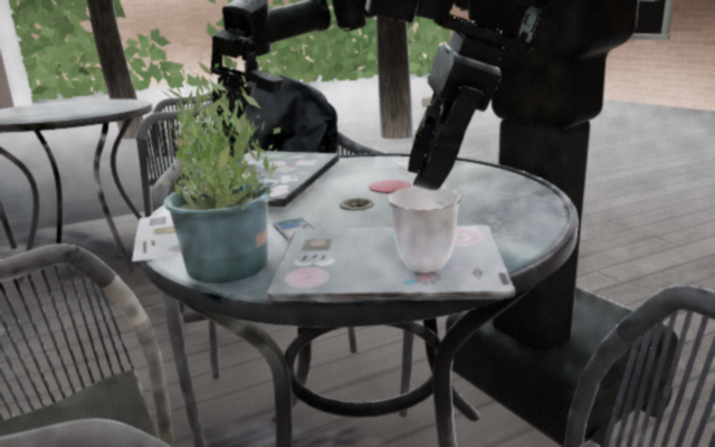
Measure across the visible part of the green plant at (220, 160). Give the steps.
Actual span ≈ 28.4 cm
Edges: (218, 282), (222, 80)
Span in pixels = √((222 - 218)² + (282 - 80)²) = 202 px
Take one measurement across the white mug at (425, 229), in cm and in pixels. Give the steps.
Actual span ≈ 7.8 cm
Edges: (393, 228), (455, 231)
Span in pixels = √((455 - 393)² + (231 - 228)²) = 62 px
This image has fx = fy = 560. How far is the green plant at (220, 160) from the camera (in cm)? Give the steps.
Distance from the camera = focal length × actual span / span in pixels = 560 × 28.4 / 202 = 78.7 cm
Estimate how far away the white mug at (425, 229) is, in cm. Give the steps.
Distance from the camera = focal length × actual span / span in pixels = 560 × 7.8 / 62 = 70.5 cm
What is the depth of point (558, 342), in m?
1.44
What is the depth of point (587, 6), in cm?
105.5
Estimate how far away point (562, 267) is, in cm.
135.9
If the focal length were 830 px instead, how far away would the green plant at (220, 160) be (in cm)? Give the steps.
Distance from the camera = focal length × actual span / span in pixels = 830 × 28.4 / 202 = 116.7 cm
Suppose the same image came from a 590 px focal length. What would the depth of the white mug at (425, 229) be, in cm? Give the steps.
Distance from the camera = focal length × actual span / span in pixels = 590 × 7.8 / 62 = 74.2 cm
